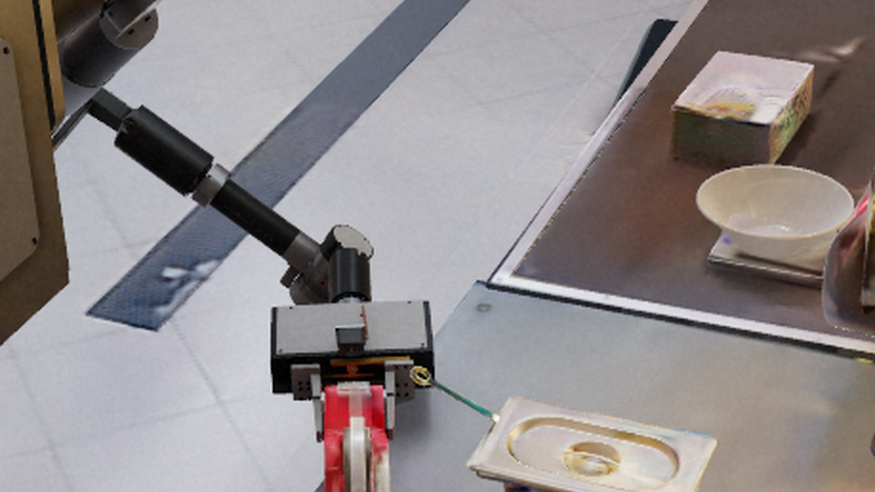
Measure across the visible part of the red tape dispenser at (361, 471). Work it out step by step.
Physical span ≈ 5.5 cm
Opposite edges: (324, 471), (388, 471)
Span in the image = 388 - 324 = 64 px
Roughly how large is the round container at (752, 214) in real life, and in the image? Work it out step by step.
Physical span ≈ 15.3 cm
Opposite edges: (701, 212), (852, 212)
Span in the image = 852 - 701 = 151 px
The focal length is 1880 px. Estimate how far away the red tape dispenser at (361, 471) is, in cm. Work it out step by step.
Distance = focal length * physical span / span in the image = 1880 * 5.5 / 64 = 161.6 cm
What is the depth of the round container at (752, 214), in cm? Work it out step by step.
Distance = focal length * physical span / span in the image = 1880 * 15.3 / 151 = 190.5 cm
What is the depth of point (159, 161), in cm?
195.5
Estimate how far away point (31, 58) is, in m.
1.377
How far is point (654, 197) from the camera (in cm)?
213.1
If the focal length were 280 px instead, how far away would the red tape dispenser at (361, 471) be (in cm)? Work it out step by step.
Distance = focal length * physical span / span in the image = 280 * 5.5 / 64 = 24.1 cm
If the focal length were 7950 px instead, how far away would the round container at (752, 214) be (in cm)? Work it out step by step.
Distance = focal length * physical span / span in the image = 7950 * 15.3 / 151 = 805.5 cm
